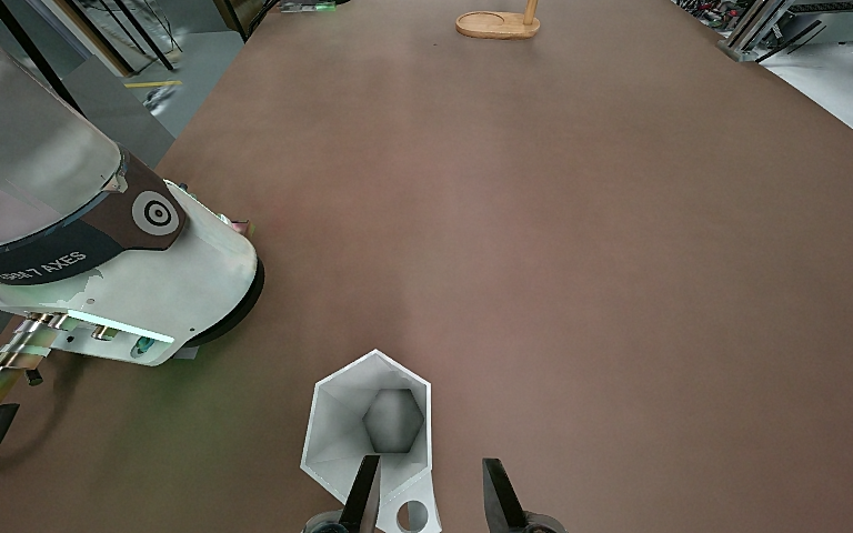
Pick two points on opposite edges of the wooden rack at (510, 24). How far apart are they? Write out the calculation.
Physical size ≈ 20.7 cm
Edge pixels: (460, 33), (535, 17)
Size in pixels = sqrt((535 - 460)^2 + (33 - 17)^2) = 77 px
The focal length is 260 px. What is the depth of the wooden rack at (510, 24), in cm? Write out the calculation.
Distance from the camera = focal length * physical size / size in pixels = 260 * 20.7 / 77 = 69.9 cm
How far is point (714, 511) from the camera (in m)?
0.210
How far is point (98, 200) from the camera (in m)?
0.170
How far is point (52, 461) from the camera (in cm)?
24.2
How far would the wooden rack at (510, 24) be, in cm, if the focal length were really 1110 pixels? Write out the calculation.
Distance from the camera = focal length * physical size / size in pixels = 1110 * 20.7 / 77 = 298.4 cm
